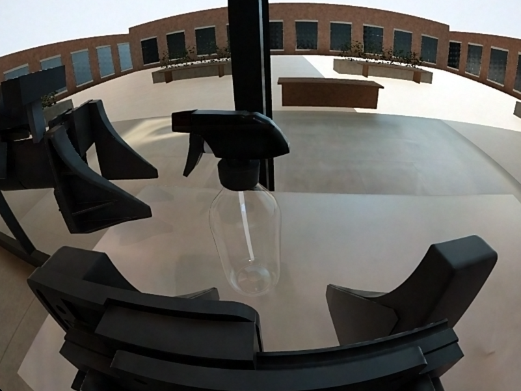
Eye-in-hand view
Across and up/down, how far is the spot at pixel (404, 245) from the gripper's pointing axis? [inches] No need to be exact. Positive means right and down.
7, 3
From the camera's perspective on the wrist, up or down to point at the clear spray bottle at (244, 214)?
up
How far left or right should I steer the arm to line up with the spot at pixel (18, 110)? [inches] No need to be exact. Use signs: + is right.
-11
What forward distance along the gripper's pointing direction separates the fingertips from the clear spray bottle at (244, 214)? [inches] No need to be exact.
2
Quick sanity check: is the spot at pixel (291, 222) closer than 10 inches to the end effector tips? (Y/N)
Y.
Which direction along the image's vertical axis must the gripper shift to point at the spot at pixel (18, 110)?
up
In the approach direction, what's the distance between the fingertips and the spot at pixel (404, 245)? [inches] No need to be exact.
5
